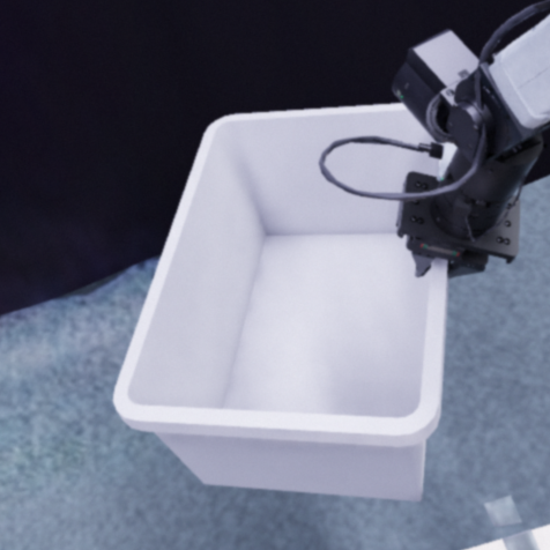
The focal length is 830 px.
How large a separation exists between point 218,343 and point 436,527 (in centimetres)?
54.1

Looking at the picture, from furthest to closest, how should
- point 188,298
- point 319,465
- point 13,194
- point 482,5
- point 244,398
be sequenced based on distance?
1. point 13,194
2. point 482,5
3. point 244,398
4. point 188,298
5. point 319,465

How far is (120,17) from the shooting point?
1.224 m

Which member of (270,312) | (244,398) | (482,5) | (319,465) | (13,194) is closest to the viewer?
(319,465)

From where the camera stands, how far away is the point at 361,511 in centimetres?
127.6

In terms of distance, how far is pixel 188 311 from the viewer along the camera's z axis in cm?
84.4

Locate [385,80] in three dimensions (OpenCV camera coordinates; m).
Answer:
(0.176, -0.312, 1.328)

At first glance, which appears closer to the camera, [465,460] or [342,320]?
[342,320]

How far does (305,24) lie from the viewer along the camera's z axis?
122.2cm

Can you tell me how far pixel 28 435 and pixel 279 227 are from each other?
684 millimetres

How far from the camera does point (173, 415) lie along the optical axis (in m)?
0.699

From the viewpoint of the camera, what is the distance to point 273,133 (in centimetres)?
94.1

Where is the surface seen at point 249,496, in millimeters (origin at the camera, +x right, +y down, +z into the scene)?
(-41, 348, 1317)

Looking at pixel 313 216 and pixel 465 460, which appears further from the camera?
pixel 465 460

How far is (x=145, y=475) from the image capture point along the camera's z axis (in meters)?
1.366

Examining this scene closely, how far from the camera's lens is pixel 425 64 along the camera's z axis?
25.07 inches

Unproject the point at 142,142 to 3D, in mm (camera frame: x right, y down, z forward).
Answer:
(-227, -227, 1415)

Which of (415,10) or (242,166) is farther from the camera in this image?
(415,10)

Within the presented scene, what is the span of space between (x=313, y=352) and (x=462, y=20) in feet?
2.033

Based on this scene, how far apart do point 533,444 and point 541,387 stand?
101 mm

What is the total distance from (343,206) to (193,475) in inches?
22.93

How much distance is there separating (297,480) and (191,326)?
185 millimetres

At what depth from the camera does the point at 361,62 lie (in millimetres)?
1291
